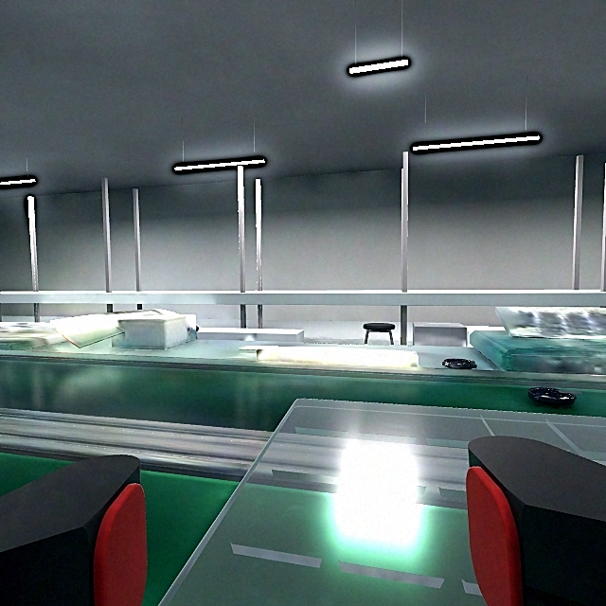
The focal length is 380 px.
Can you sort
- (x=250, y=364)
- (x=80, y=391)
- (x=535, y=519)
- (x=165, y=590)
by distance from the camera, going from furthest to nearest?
(x=250, y=364), (x=80, y=391), (x=165, y=590), (x=535, y=519)

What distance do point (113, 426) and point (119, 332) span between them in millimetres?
461

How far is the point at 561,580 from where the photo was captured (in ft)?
0.253

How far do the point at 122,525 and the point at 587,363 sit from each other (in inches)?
23.73

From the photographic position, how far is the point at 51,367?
626 millimetres

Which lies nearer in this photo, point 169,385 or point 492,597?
point 492,597

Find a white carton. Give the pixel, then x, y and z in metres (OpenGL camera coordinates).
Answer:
(173,330), at (-0.277, -0.060, -0.804)

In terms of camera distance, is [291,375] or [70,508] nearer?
[70,508]

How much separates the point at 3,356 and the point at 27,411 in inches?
15.48

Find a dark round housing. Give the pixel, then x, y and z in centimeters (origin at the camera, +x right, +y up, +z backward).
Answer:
[562,396], at (29.9, -10.7, -43.2)

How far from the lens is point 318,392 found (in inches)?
18.67

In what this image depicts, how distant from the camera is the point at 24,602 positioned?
0.244 ft

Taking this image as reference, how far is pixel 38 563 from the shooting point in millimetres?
76

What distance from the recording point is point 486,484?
9.5cm

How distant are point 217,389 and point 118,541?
16.11 inches

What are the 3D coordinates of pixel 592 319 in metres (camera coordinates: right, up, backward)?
(0.519, -0.030, -0.673)

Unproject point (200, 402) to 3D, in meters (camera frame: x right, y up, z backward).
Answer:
(-0.120, -0.117, -0.438)

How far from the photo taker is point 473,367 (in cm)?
57.4

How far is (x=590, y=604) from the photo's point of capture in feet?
0.244
